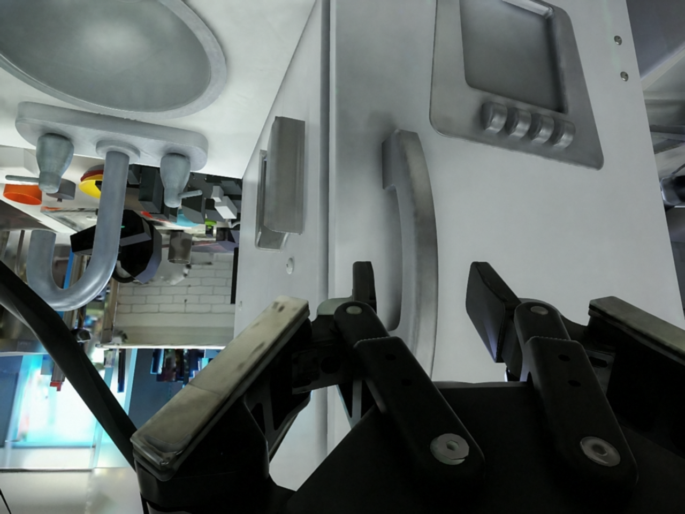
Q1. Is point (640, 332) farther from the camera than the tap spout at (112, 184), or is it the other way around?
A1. tap spout at (112, 184)

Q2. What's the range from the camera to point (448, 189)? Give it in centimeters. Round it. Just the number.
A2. 24

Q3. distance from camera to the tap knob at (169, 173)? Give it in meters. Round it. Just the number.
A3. 0.40

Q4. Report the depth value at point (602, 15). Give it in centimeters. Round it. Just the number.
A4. 33

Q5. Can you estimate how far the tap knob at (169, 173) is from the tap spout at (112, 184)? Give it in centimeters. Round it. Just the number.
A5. 5

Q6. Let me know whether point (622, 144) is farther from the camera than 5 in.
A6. Yep.

